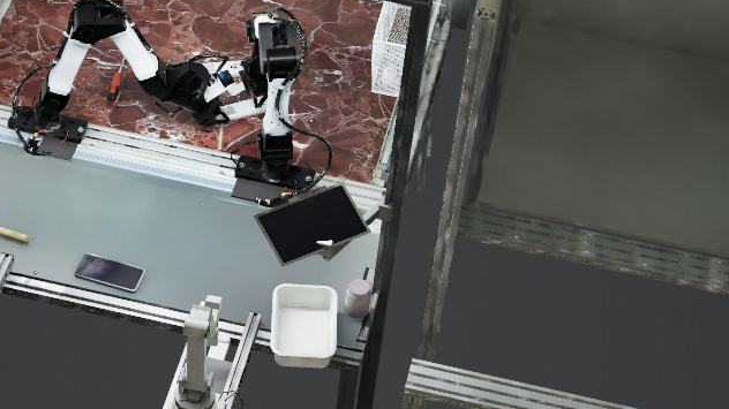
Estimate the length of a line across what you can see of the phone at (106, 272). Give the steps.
Actual size ≈ 16.3 cm
Edge pixels: (78, 264), (141, 282)
Apparent size = √((141 − 78)² + (282 − 264)²) = 66 px
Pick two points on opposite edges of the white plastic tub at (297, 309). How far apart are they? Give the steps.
Actual size ≈ 15.4 cm
Edge pixels: (271, 324), (336, 327)
Apparent size = √((336 − 271)² + (327 − 324)²) = 65 px
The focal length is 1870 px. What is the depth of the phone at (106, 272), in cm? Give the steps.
Depth = focal length × actual size / apparent size = 1870 × 16.3 / 66 = 461.8 cm
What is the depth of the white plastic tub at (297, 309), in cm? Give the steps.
Depth = focal length × actual size / apparent size = 1870 × 15.4 / 65 = 443.0 cm
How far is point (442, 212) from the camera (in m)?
4.281
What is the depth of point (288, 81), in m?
4.516
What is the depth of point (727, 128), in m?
4.971
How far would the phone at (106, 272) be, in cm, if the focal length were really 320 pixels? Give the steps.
Depth = focal length × actual size / apparent size = 320 × 16.3 / 66 = 79.0 cm
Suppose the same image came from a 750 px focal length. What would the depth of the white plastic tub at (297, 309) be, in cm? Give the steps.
Depth = focal length × actual size / apparent size = 750 × 15.4 / 65 = 177.7 cm
